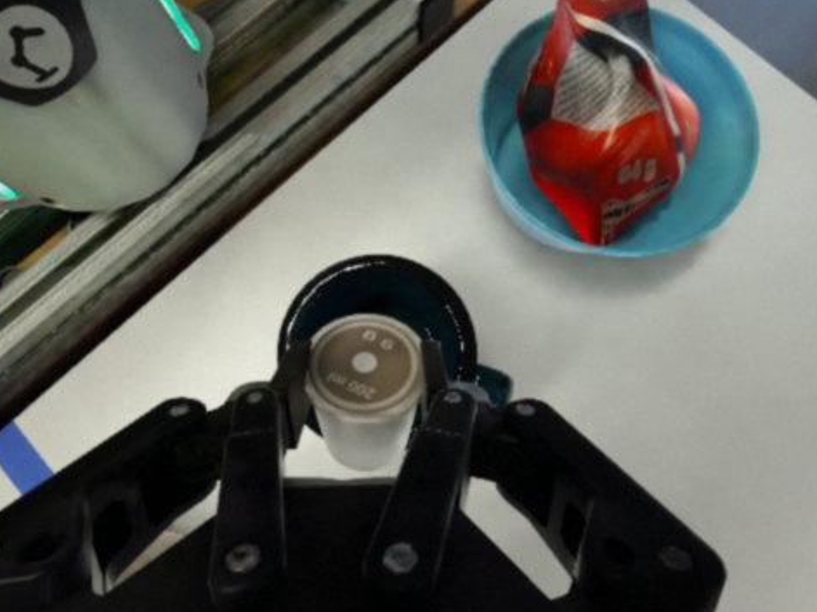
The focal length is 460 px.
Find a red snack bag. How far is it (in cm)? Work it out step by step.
Position in the image: (611, 94)
Endpoints: (555, 11), (645, 209)
Size in the image = √((645 - 555)² + (209 - 11)²) = 217 px
True size ≈ 13.2 cm
Distance from the camera = focal length × true size / size in the image = 460 × 13.2 / 217 = 28.0 cm
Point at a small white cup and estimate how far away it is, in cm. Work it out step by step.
Position in the image: (363, 349)
Endpoints: (363, 314), (363, 471)
Size in the image = 471 - 314 = 157 px
True size ≈ 6.2 cm
Distance from the camera = focal length × true size / size in the image = 460 × 6.2 / 157 = 18.2 cm
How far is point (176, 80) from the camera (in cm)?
28.3
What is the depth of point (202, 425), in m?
0.123
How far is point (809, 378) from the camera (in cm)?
32.7
